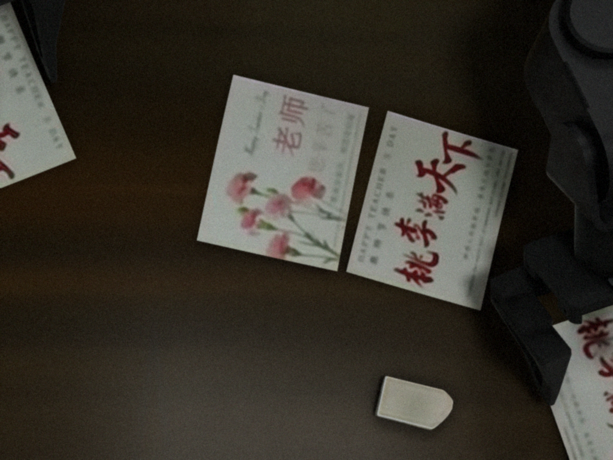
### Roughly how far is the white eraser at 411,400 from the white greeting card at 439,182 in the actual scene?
~14 cm

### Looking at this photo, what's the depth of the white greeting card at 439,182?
~87 cm

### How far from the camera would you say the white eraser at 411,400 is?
~83 cm

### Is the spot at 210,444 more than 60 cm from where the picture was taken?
yep

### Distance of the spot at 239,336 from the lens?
~83 cm

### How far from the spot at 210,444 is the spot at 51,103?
~23 cm

